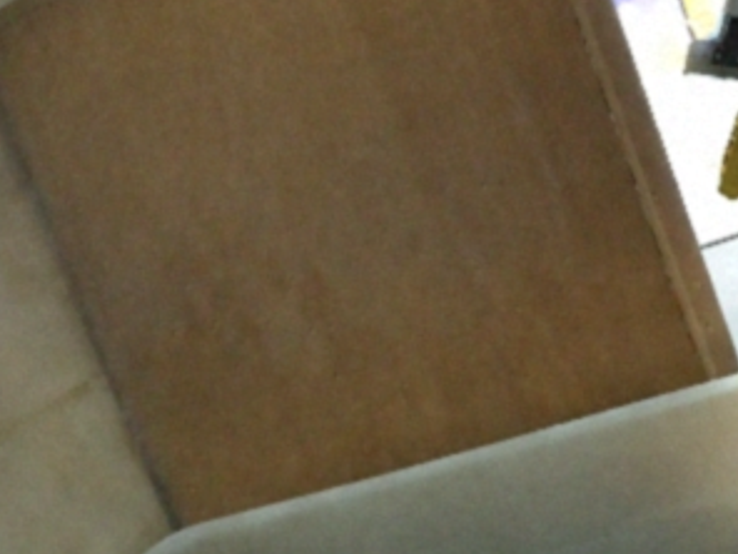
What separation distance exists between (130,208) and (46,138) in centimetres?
8.2

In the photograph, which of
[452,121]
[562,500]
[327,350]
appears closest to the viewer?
[562,500]

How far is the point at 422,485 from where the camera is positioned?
0.451 metres

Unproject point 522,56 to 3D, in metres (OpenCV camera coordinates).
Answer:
(0.093, -0.134, 0.440)

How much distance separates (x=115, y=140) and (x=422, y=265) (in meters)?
0.237

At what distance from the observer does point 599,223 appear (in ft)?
1.459

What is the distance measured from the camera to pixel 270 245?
0.505 meters

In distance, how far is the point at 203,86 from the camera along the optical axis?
0.498 meters

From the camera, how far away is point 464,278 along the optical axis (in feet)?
1.551

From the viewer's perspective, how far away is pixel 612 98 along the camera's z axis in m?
0.431

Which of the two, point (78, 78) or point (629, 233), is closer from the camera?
point (629, 233)

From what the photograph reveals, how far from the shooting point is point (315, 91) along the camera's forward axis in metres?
0.478

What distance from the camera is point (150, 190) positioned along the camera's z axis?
522 millimetres

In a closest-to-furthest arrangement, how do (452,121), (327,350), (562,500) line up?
1. (562,500)
2. (452,121)
3. (327,350)

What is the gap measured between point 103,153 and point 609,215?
0.351 meters

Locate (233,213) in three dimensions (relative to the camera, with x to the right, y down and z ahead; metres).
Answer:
(-0.094, -0.044, 0.508)

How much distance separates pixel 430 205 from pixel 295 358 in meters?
0.145

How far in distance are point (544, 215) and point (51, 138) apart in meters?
0.356

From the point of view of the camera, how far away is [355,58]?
467mm

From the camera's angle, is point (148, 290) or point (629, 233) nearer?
point (629, 233)

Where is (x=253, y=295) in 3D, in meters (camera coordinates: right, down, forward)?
(-0.081, 0.013, 0.515)

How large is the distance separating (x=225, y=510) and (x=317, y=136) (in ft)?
0.944

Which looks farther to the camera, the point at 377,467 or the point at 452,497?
the point at 377,467
